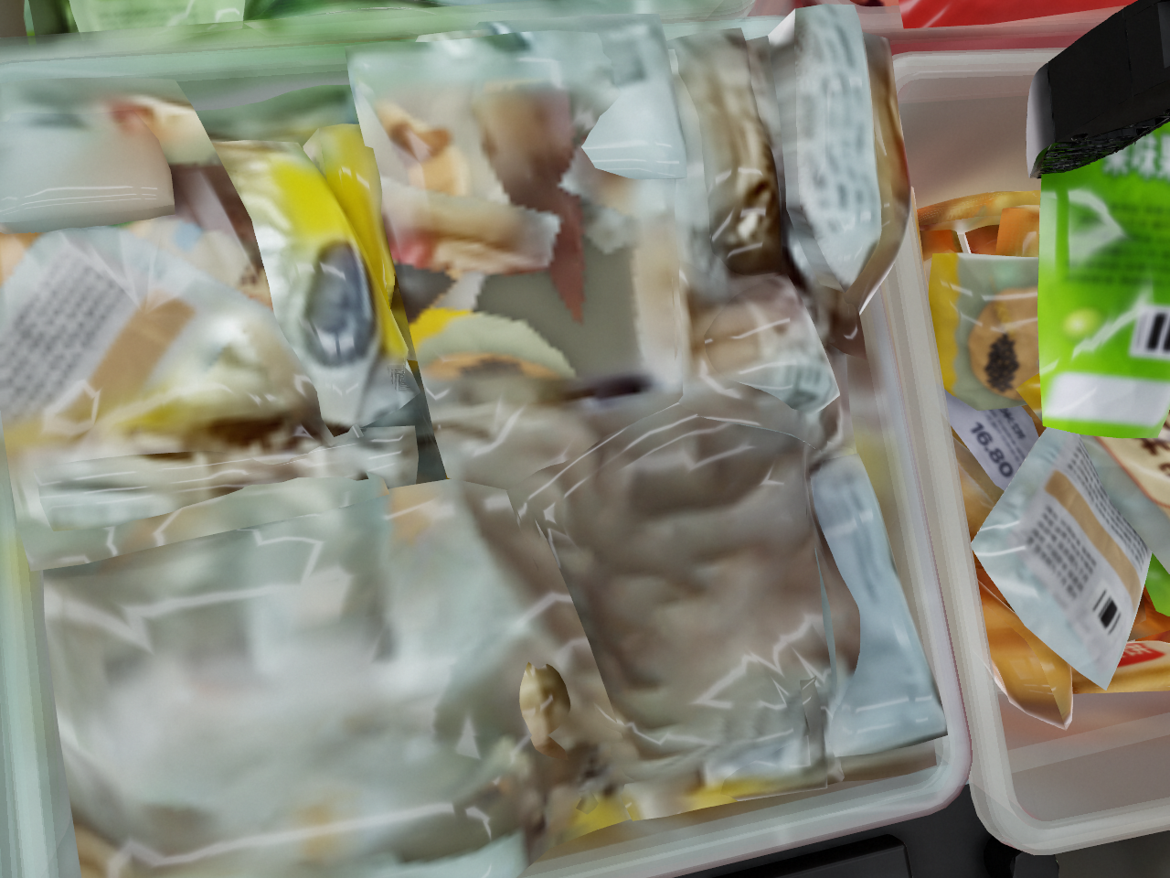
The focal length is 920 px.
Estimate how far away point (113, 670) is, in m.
0.279
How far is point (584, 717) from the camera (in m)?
0.294
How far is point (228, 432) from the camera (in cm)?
27.7
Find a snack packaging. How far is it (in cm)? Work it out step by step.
Position in the image: (572, 185)
Edges: (500, 21), (578, 454)
Size in pixels = sqrt((578 - 500)^2 + (454 - 21)^2) = 440 px
True size: about 14.5 cm
Distance from the camera = focal length * true size / size in pixels = 920 * 14.5 / 440 = 30.3 cm
